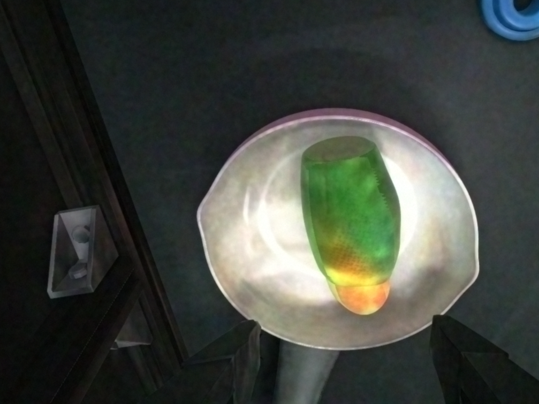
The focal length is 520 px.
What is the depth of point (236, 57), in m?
0.22
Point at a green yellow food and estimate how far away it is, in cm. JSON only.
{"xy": [370, 238], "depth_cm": 21.1}
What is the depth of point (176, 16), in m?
0.22
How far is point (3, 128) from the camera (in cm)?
21.3
